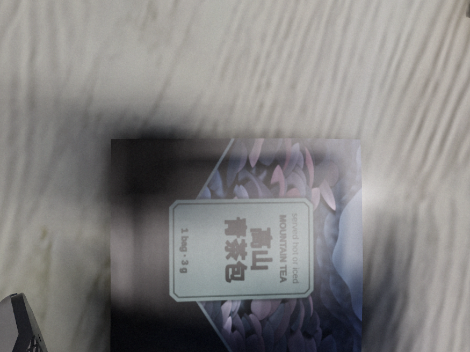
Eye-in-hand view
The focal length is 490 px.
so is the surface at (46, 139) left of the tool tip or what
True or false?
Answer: True
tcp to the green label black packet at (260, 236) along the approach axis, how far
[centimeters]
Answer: 3.6 centimeters
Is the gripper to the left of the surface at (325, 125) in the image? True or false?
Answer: True
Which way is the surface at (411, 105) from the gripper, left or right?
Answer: Right
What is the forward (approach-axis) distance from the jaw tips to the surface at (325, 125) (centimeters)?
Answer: 6.7 centimeters
